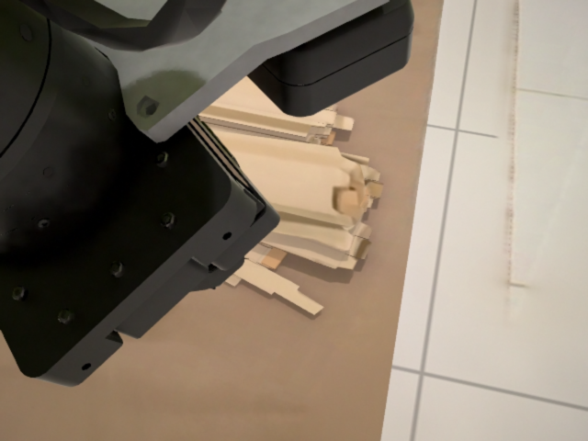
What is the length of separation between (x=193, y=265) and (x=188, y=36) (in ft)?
0.24

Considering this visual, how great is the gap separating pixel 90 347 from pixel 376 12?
105 mm

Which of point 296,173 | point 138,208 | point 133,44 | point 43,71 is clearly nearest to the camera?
point 133,44

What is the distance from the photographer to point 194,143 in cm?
17.5

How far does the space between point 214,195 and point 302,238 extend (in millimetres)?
411

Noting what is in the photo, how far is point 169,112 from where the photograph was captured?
0.17 metres

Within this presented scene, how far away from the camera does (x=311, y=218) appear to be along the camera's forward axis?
575 mm

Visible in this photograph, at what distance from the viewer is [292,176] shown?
1.998 ft

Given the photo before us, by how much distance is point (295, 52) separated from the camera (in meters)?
0.18

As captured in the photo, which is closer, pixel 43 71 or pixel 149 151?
pixel 43 71

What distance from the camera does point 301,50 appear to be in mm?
179

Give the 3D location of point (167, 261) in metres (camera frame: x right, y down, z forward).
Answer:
(-0.028, 0.009, 0.167)

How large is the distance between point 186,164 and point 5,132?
4.1 centimetres

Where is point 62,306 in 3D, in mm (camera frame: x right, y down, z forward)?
(-53, 20, 173)

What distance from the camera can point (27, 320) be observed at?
6.94 inches

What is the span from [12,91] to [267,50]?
0.182 feet

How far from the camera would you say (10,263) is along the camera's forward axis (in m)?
0.18

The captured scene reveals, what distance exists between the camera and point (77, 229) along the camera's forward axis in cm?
17.7

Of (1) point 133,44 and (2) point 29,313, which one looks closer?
(1) point 133,44

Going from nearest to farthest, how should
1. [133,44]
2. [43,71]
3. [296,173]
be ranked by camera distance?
[133,44] → [43,71] → [296,173]

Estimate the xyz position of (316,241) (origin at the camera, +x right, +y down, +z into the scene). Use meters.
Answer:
(0.017, 0.015, 0.561)

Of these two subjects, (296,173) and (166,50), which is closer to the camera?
(166,50)
